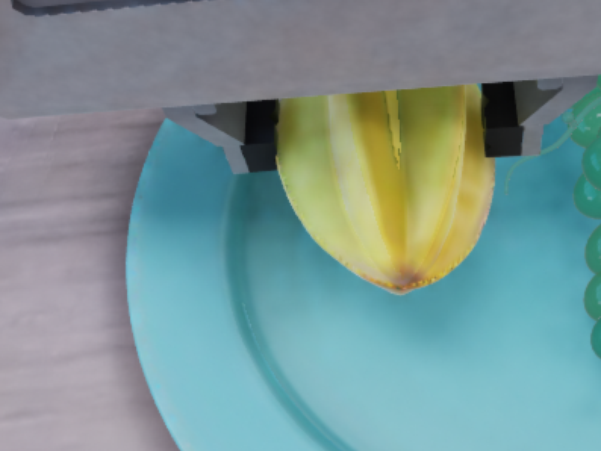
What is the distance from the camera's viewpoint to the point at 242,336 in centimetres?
30.1

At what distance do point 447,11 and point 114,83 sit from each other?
78mm

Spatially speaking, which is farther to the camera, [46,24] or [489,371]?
[489,371]

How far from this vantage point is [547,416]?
290 mm

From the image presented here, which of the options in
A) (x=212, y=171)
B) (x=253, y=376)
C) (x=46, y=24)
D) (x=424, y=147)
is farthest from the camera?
(x=212, y=171)

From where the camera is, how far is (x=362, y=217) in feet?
0.79

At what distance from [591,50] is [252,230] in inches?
5.56

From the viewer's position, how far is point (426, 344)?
302mm

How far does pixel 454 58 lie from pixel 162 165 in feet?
0.46

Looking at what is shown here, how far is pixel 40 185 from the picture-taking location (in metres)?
0.35

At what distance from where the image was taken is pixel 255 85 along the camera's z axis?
227 millimetres

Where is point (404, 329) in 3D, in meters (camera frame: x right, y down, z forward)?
(0.032, 0.032, 0.305)

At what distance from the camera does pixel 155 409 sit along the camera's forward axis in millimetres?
304

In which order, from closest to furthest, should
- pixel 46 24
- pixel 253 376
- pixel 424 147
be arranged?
pixel 46 24
pixel 424 147
pixel 253 376

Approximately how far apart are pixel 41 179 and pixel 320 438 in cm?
13.8

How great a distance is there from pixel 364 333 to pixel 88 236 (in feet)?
0.33

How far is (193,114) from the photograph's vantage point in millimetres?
251

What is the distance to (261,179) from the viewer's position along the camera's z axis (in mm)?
335

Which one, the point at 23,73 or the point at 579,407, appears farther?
the point at 579,407

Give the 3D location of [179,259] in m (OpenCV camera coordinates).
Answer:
(-0.039, 0.011, 0.313)

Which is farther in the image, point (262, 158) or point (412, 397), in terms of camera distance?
point (412, 397)

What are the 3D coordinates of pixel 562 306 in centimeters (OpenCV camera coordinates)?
(7.9, 2.5, 30.6)
